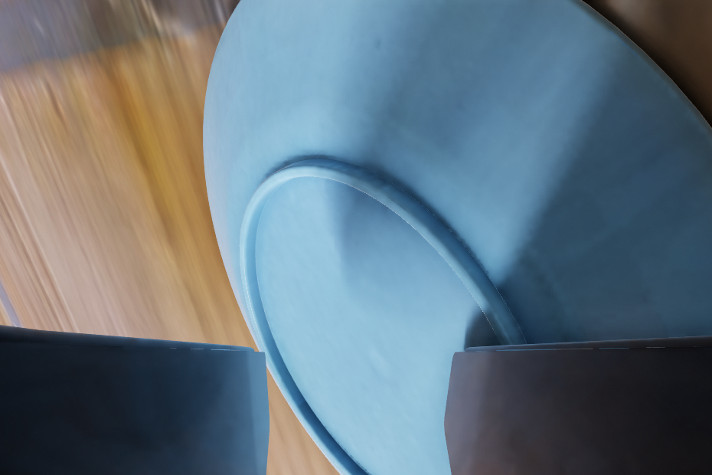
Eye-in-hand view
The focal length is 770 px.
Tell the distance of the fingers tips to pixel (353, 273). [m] The gap between the jaw tips and pixel (353, 273) is about 0.016m.
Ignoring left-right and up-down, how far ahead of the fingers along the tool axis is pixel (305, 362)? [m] In the gripper's forward direction, the gap from the tips to pixel (305, 362) measures 0.025m.
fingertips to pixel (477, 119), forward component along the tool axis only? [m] Ignoring sideways offset, pixel (477, 119) is ahead of the fingertips along the approach axis by 0.006m.
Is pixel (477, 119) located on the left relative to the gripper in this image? No
